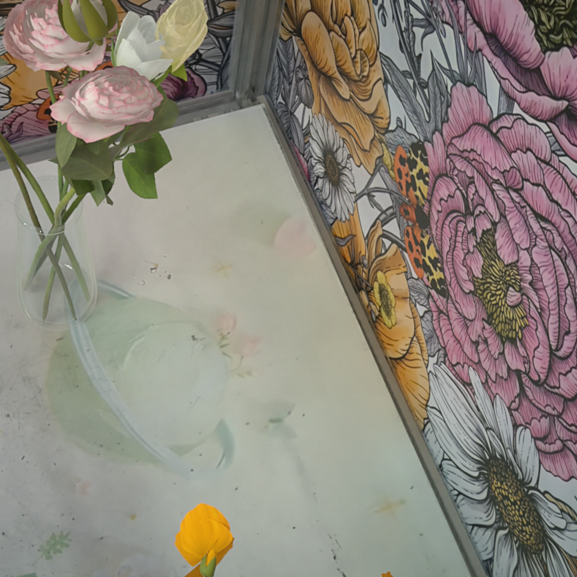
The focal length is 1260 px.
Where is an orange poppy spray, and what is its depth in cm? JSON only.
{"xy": [198, 525], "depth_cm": 99.7}
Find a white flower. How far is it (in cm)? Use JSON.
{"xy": [139, 45], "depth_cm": 98.7}
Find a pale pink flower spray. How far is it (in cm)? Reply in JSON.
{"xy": [100, 105], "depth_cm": 90.6}
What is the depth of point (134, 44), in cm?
99.0
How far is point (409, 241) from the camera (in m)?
1.279
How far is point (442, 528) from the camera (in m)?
1.313
